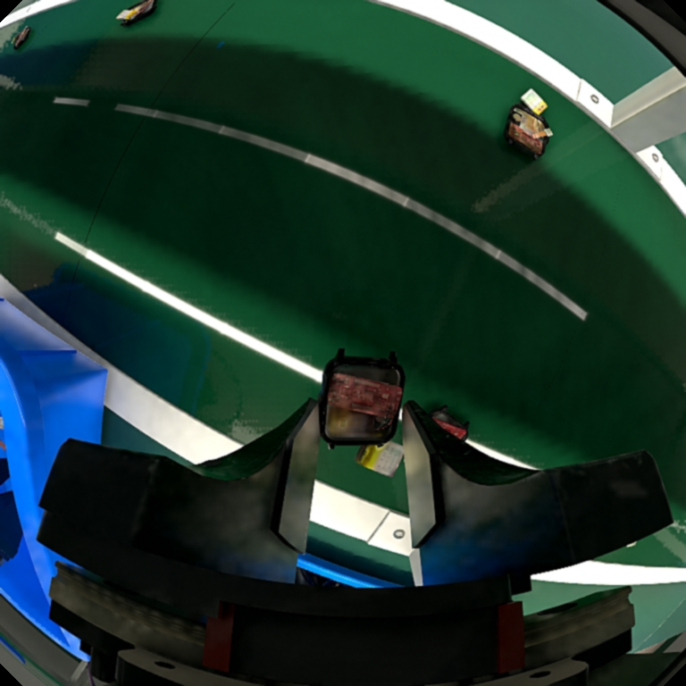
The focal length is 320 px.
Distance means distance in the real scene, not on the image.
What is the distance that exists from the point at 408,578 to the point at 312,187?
348mm

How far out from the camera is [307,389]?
227mm

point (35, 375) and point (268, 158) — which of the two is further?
point (268, 158)

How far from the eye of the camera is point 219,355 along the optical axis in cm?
22.5

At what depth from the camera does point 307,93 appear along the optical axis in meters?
0.20

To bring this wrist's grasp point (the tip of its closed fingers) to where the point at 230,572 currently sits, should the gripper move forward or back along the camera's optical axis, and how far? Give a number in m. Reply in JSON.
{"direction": "back", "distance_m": 0.092}

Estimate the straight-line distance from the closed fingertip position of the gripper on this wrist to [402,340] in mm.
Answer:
91

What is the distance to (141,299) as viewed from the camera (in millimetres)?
221

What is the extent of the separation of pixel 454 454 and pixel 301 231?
0.18m

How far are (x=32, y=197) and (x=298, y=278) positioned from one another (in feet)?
1.07

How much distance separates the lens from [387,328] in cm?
22.0

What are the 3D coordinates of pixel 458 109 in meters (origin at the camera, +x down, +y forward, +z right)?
(-0.183, 0.196, 0.090)

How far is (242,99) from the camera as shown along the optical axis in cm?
19.8

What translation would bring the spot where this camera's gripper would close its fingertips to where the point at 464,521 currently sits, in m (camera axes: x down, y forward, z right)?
(0.013, -0.082, 0.018)

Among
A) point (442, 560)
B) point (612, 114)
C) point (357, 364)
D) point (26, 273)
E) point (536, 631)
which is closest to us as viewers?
point (536, 631)

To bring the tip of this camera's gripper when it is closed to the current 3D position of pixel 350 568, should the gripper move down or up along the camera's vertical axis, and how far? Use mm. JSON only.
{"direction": "down", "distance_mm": 183}

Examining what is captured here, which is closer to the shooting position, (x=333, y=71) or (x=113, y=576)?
(x=113, y=576)

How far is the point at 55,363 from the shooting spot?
17.5 centimetres

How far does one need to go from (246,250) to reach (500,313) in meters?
0.19

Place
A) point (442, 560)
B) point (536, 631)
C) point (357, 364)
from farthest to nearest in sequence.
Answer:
point (357, 364) → point (442, 560) → point (536, 631)

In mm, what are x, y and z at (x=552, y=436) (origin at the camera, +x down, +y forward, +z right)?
(80, 229, 179)

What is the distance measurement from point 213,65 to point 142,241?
0.17m

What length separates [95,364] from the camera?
21.7cm

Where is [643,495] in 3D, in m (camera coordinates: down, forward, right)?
(0.019, 0.024, 0.037)

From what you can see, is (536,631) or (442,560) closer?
(536,631)

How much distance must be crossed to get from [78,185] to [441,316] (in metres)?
0.34

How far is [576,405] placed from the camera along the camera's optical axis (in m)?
0.23
